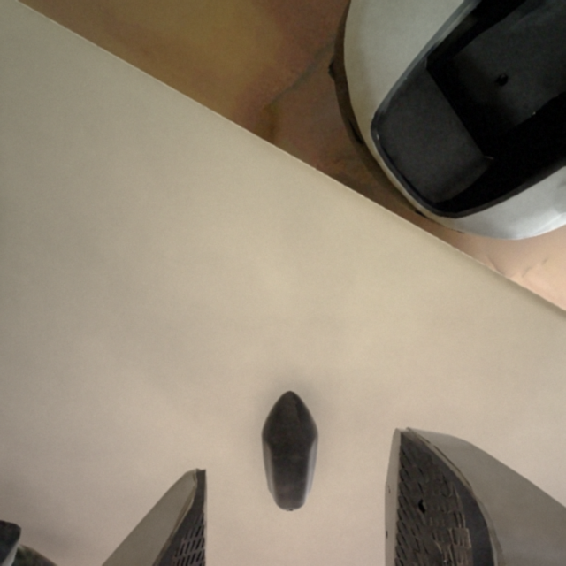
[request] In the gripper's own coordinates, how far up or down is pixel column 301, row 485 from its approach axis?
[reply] down: 1.1 centimetres
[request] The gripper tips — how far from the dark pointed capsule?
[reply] roughly 0.9 centimetres
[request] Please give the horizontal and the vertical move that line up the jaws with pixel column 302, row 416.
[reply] right: 0.2 centimetres, then up: 1.4 centimetres
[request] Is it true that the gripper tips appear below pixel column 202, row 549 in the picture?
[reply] no
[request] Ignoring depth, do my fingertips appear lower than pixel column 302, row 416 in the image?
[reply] yes
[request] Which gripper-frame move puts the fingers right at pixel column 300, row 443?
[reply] right: 0.2 centimetres, then up: 0.7 centimetres, then forward: 0.6 centimetres
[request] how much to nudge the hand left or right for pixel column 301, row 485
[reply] right: 0.2 centimetres
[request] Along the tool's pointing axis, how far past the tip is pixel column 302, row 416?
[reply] roughly 0.8 centimetres
